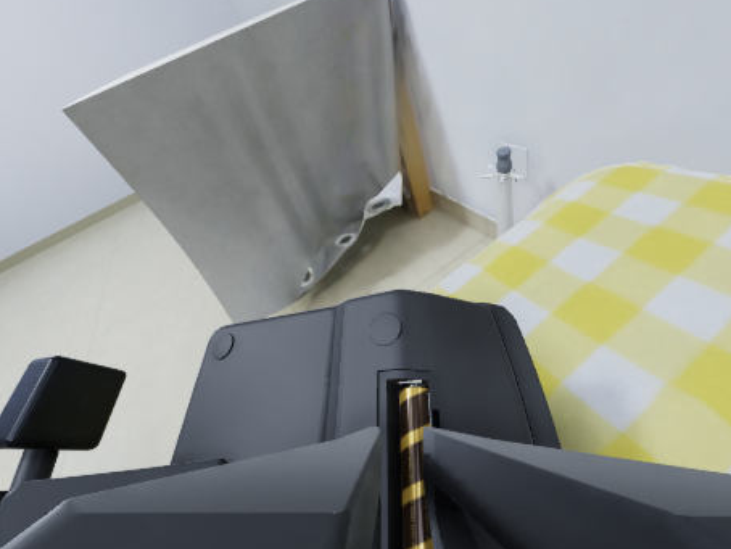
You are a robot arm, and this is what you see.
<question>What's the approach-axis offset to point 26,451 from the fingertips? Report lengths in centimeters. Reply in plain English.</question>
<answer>The forward distance from the fingertips along the gripper's pointing direction to point 26,451 is 7.8 centimeters.</answer>
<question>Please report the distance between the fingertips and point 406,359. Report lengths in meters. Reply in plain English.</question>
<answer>The straight-line distance between the gripper tips and point 406,359 is 0.028 meters.</answer>
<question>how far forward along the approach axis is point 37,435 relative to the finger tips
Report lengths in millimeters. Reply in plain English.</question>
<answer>Depth-wise, along the approach, point 37,435 lies in front of the fingers by 74 millimeters.</answer>
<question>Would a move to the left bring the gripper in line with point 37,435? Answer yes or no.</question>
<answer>yes</answer>
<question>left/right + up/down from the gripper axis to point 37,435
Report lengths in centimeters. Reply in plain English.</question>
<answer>The in-plane displacement from the gripper axis to point 37,435 amounts to 16.9 centimeters left and 3.1 centimeters down.</answer>
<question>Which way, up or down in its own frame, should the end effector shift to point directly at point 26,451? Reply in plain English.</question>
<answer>For pointing at point 26,451, the required vertical shift in the end effector's frame is down.</answer>
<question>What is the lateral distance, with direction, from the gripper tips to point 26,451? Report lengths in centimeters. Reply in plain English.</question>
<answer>In the left-right direction, point 26,451 is displaced from the claw by 17.7 centimeters left.</answer>
